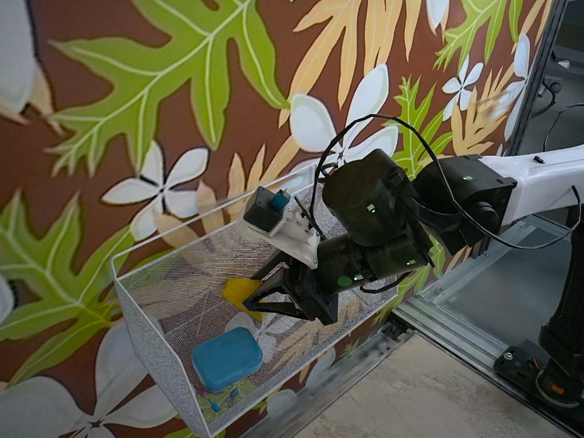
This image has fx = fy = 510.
<question>Verify: the white mesh basket at pixel (134, 318) has smaller depth from the camera than point (284, 151).
(a) Yes
(b) No</question>
<answer>a</answer>
<question>Compute the norm of the vector from the blue box at pixel (210, 361) to point (293, 364).
(a) 0.17 metres
(b) 0.09 metres
(c) 0.61 metres
(d) 0.32 metres</question>
<answer>b</answer>
<question>Does the blue box at pixel (210, 361) lie beyond 0.3 metres of the camera?
(a) No
(b) Yes</question>
<answer>b</answer>
<question>So how far away from us is point (196, 203) in this picture?
(a) 0.50 metres
(b) 0.74 metres</question>
<answer>a</answer>
<question>Please tell me the depth of point (35, 87) as seen from the camera.
(a) 0.35 metres
(b) 0.69 metres
(c) 0.18 metres</question>
<answer>a</answer>
<question>i need the depth for point (293, 364)
(a) 1.57 metres
(b) 0.91 metres
(c) 0.31 metres
(d) 0.53 metres</question>
<answer>d</answer>
